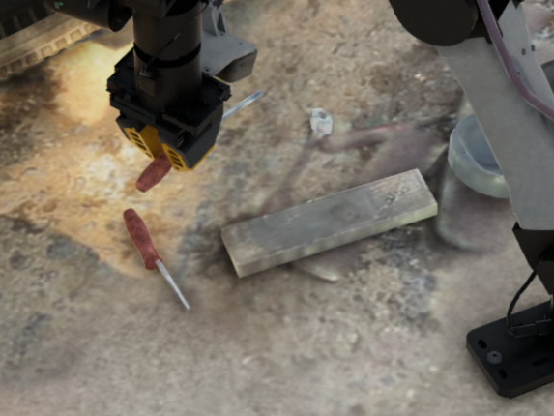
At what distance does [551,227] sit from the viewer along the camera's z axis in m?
1.59

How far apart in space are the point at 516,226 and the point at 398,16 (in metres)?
0.23

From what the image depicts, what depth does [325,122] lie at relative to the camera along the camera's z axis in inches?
74.01

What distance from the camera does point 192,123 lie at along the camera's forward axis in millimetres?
1699

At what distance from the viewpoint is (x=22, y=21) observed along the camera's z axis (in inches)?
77.83

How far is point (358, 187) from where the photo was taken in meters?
1.82

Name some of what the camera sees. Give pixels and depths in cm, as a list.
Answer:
- grey flat sharpening stone (381, 204): 180.7 cm
- small metal nut (319, 123): 188.2 cm
- red handled screwdriver (144, 186): 176.4 cm

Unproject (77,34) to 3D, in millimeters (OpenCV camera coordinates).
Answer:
(-192, -167, 1944)

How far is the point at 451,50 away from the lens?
4.942 ft

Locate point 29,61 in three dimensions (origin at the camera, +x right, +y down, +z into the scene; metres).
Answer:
(-0.238, -0.141, 1.936)

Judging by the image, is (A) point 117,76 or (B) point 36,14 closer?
(A) point 117,76

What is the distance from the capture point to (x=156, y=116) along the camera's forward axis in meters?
1.71

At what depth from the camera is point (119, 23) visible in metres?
1.69

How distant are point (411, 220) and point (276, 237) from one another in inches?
4.92

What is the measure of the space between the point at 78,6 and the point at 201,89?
0.13 metres

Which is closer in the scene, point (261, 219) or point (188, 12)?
point (188, 12)

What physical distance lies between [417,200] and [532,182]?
24.4cm

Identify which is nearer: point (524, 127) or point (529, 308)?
point (524, 127)
